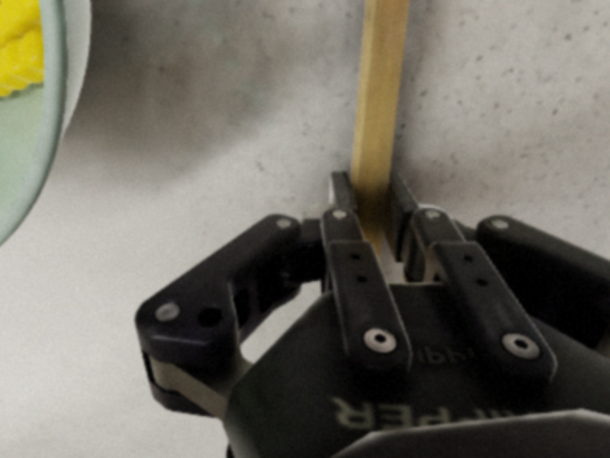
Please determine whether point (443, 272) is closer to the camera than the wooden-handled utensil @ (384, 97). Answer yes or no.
yes
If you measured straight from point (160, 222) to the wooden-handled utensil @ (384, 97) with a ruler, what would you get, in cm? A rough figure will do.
12 cm
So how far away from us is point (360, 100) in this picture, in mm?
138 mm
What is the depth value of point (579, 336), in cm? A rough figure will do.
11 cm
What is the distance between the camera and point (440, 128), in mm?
170 mm
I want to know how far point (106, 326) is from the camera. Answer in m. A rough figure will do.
0.23 m
